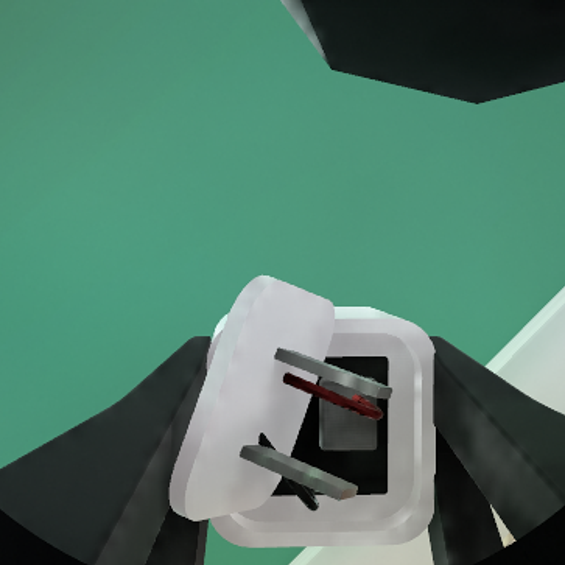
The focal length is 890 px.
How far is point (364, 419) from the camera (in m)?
0.12
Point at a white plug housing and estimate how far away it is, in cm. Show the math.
Position in the image: (335, 433)
Edges: (287, 546), (358, 306)
Size in the image = √((358 - 287)² + (546 - 306)²) = 250 px
Physical size ≈ 3.6 cm
Depth = focal length × physical size / size in the image = 890 × 3.6 / 250 = 12.8 cm
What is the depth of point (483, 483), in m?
0.10
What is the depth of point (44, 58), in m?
0.18
